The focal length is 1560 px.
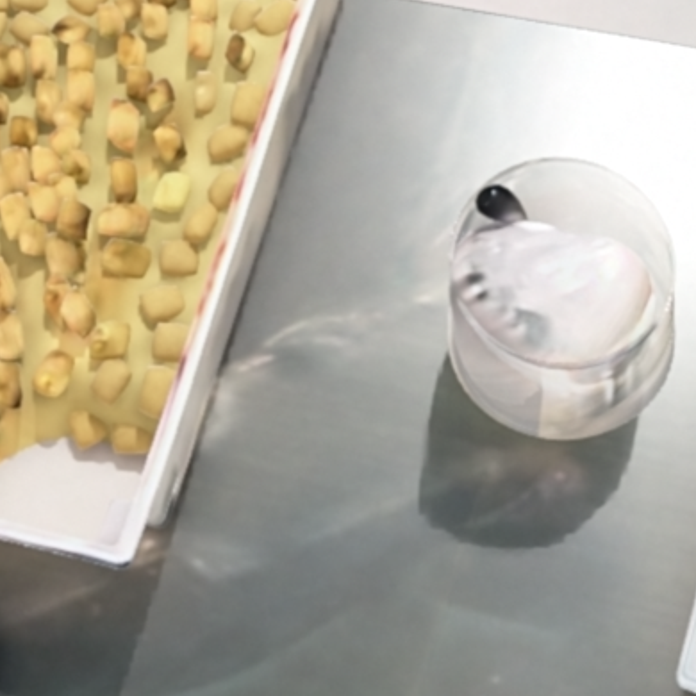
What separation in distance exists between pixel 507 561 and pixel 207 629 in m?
0.190

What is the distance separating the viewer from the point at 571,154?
1.043 m

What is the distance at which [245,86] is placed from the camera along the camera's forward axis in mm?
1005

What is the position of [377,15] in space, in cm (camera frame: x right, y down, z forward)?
(2.1, -23.3, 109.8)

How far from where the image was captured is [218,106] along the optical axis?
1.020 meters

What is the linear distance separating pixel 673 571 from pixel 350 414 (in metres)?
0.225

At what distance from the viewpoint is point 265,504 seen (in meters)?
0.988

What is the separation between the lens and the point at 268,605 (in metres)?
0.965

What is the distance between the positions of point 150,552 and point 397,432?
0.565 ft

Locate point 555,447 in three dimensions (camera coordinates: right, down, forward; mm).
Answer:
(131, 62, 976)

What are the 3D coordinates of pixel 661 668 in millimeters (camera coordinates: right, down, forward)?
(187, 191, 922)

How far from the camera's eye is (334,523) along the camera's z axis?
0.978m

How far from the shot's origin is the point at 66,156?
1027 mm

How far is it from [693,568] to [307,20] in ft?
1.369

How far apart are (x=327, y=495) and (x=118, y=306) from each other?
0.178 meters

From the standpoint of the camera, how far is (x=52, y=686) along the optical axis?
96.5 centimetres

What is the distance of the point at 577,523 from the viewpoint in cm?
95.8
